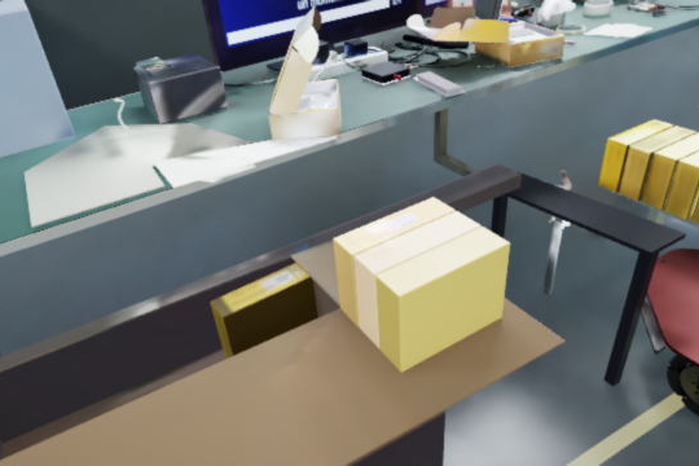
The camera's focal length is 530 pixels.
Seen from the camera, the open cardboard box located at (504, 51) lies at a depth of 1.5 meters.
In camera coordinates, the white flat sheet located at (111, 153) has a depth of 1.3 meters.
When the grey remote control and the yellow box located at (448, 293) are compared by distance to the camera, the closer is the yellow box.
